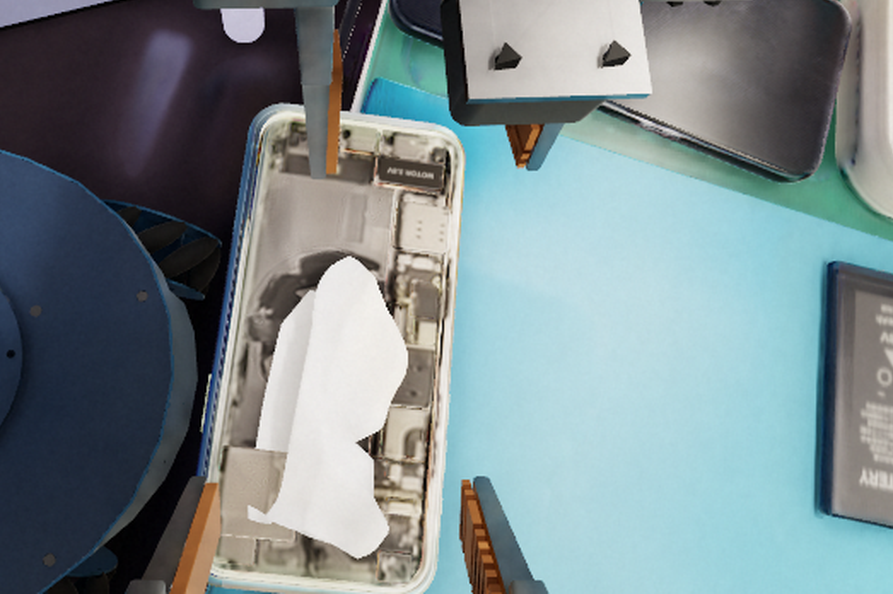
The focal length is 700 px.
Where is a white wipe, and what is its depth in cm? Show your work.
Position in the image: (340, 371)
Edges: (315, 539), (353, 258)
Size in pixels = √((353 − 315)² + (539 − 258)²) = 284 px
Actual size ≈ 8.2 cm
Depth = focal length × actual size ÷ size in pixels = 700 × 8.2 ÷ 284 = 20.2 cm
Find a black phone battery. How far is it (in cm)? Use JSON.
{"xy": [868, 485], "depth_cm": 22.2}
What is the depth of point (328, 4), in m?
0.128
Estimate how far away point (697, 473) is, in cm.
22.4
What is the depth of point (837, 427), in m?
0.226
